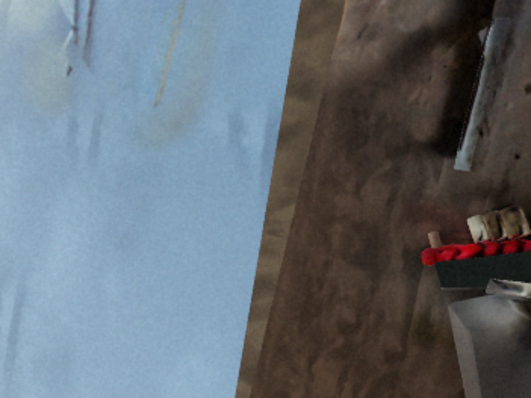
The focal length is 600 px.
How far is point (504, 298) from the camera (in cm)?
57.8
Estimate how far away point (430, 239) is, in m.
0.666
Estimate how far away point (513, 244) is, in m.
0.628
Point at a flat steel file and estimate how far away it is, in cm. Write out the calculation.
Location: (468, 143)
Edge pixels: (460, 169), (501, 18)
Span in pixels = √((501 - 460)² + (169 - 18)²) = 156 px
Physical span ≈ 17.0 cm
Distance = focal length × physical span / span in pixels = 600 × 17.0 / 156 = 65.4 cm
